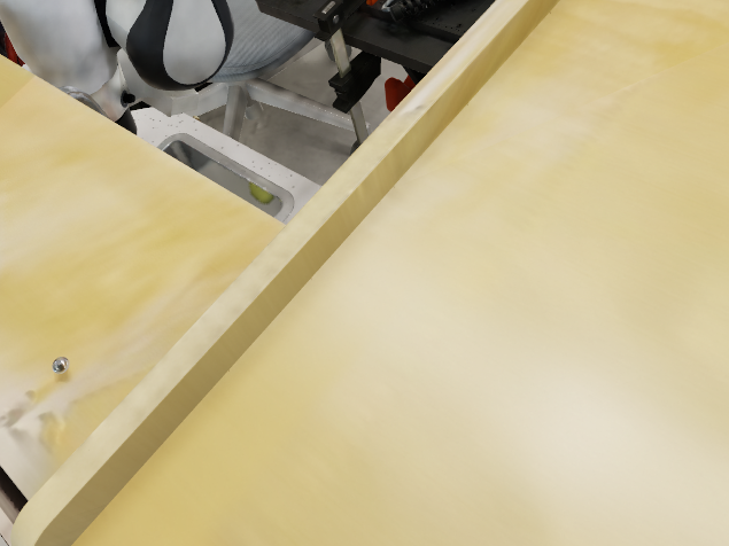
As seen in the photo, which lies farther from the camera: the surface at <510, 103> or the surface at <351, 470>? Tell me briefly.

Looks like the surface at <510, 103>.

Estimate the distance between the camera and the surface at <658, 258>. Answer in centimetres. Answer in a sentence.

That's 25.0 cm.

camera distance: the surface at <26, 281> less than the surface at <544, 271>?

Nope

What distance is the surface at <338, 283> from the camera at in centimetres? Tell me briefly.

Somewhere near 26.9 cm.

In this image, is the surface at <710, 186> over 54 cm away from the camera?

Nope

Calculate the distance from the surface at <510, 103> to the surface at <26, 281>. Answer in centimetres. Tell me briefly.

approx 23.3 cm

